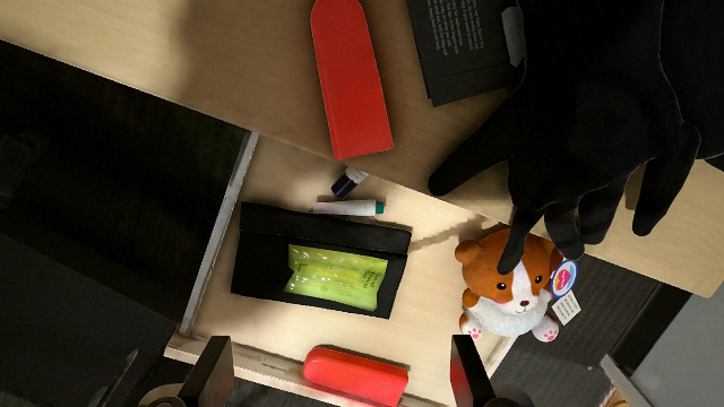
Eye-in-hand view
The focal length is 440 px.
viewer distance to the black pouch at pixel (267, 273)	0.445m
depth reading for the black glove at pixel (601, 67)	0.278m
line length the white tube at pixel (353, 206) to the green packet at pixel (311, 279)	0.090m
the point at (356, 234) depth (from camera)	0.432m
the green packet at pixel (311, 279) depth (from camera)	0.446m
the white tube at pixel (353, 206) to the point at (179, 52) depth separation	0.123m
